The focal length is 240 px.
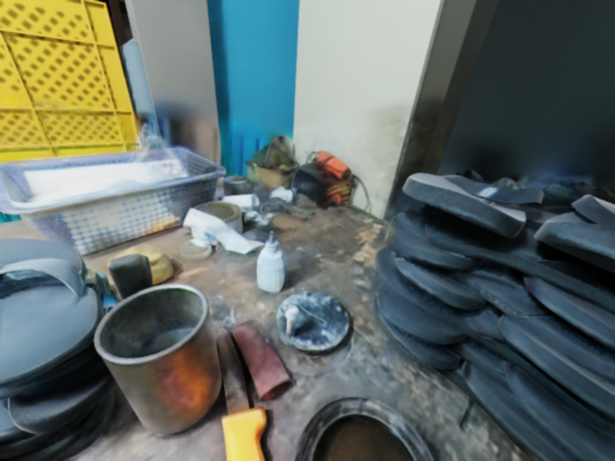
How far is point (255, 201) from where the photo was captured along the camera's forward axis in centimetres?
58.0

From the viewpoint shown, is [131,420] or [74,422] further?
[131,420]

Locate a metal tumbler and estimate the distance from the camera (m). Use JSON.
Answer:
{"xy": [145, 362], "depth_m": 0.160}

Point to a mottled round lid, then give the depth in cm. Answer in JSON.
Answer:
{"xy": [300, 314], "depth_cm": 32.5}

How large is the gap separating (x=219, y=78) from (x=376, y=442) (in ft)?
2.83

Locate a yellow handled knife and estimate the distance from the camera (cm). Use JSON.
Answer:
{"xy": [238, 441], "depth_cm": 20.4}

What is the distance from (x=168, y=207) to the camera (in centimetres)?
48.7

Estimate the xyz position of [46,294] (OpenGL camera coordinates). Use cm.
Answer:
(-22.1, -5.4, -20.2)

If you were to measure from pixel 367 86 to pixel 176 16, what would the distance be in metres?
0.46

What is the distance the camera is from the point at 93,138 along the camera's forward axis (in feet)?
1.87

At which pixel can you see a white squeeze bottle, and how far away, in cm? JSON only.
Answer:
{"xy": [275, 265], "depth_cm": 35.3}

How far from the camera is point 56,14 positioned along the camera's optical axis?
46.1 cm

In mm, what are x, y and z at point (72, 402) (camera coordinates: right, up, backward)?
(-173, -126, -176)

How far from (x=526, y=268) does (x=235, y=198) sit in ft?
1.70

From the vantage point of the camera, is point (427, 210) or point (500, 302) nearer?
point (500, 302)

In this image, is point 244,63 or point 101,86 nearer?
point 101,86

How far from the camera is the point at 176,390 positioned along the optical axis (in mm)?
188

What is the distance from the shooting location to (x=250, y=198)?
57.7 cm

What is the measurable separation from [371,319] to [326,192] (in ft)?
1.27

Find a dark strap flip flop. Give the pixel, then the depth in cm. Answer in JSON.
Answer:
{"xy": [480, 207], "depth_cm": 17.9}

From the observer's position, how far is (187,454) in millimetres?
207

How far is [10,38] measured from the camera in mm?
441
